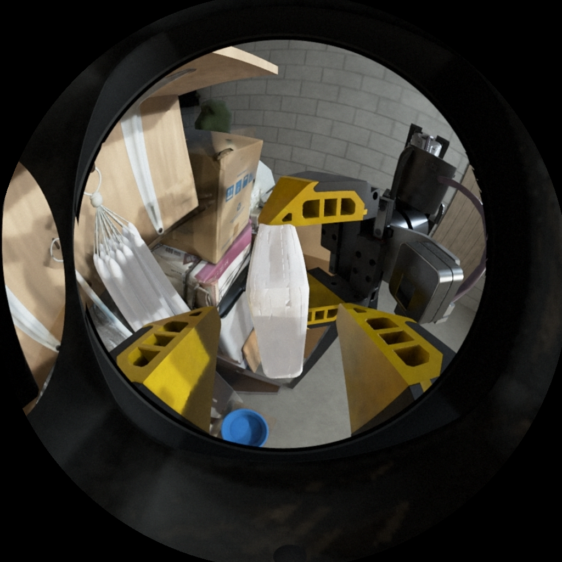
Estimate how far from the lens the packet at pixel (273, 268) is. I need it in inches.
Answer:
~3.0 in
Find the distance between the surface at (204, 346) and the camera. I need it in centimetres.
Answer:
~8.1 cm
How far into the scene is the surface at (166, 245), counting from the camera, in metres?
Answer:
~0.644 m
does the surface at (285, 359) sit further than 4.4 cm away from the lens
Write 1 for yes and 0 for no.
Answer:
1
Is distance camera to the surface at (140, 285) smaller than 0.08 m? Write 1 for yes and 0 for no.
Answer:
0
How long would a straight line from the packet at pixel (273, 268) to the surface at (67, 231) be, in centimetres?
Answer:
~6.8 cm
